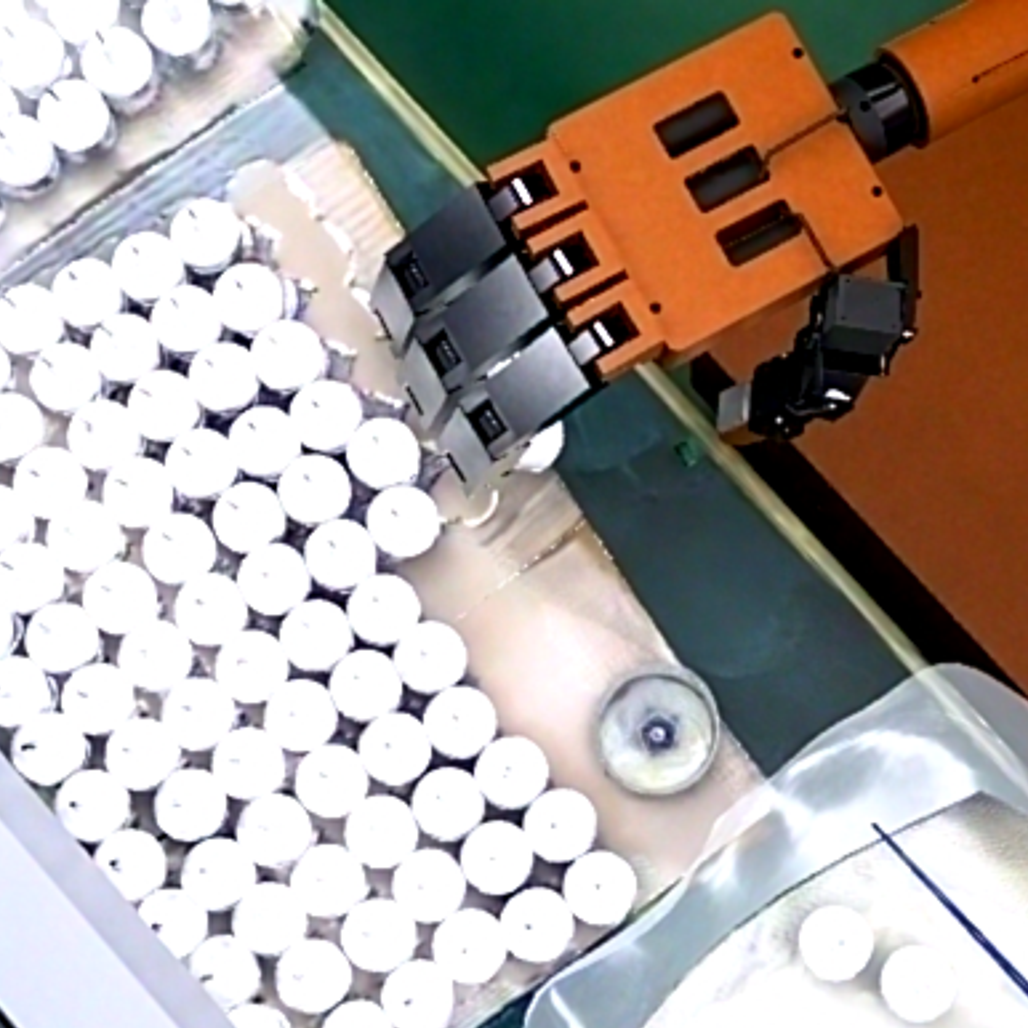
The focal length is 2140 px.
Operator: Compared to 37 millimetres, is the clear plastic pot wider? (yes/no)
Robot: yes
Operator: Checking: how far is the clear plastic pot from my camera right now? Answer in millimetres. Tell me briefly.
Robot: Approximately 1082 millimetres.
